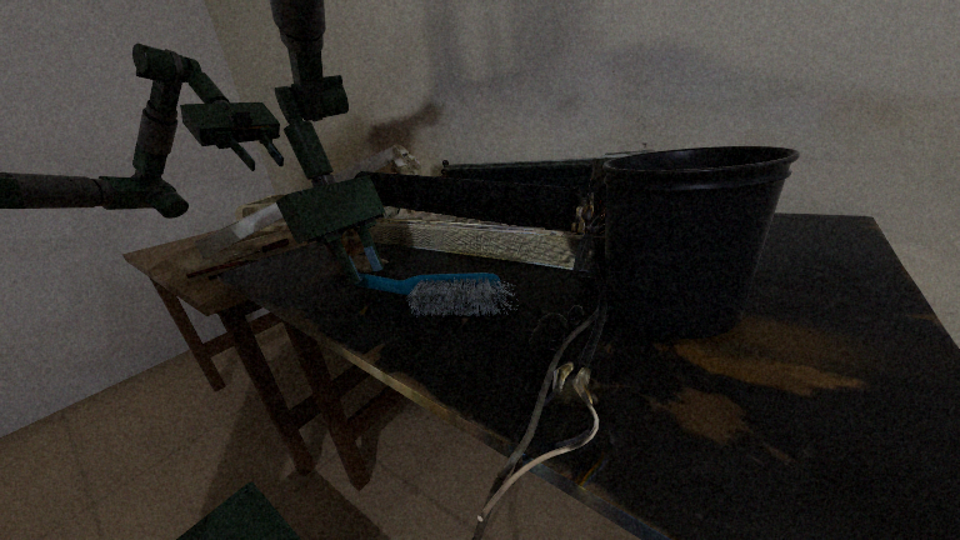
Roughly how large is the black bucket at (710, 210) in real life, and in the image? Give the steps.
Actual size ~ 24.1 cm
Edges: (700, 147), (706, 337)
Size in pixels = sqrt((706 - 700)**2 + (337 - 147)**2) = 190 px
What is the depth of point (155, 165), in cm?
82.8
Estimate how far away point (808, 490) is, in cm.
22.2
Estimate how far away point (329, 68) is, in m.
1.45
